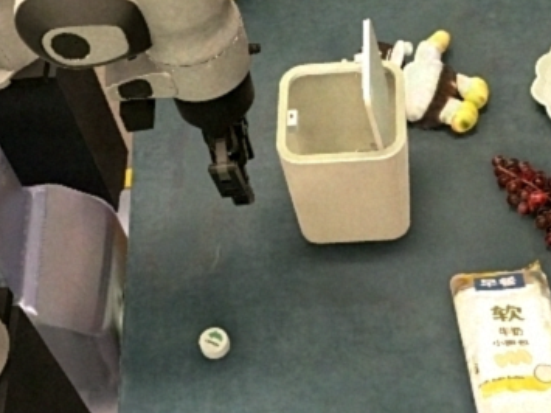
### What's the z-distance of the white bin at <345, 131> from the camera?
4.5 feet

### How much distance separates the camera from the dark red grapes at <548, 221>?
4.2 feet

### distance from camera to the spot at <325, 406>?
4.0 feet

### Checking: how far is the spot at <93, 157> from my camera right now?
5.6 feet

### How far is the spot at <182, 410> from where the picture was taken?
4.1 feet

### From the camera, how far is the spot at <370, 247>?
4.3 feet

